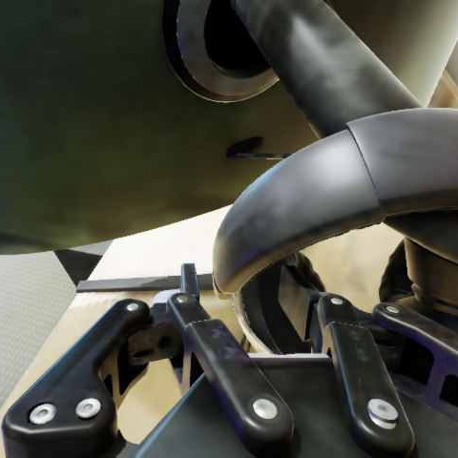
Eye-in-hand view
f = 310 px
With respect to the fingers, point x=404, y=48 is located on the right.
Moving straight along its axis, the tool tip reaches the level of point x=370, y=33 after 0.161 m.
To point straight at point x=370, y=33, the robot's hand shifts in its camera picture up.
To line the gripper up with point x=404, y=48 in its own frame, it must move 0.162 m up.
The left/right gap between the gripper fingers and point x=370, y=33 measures 0.144 m right.
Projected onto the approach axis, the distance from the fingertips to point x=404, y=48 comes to 0.199 m.
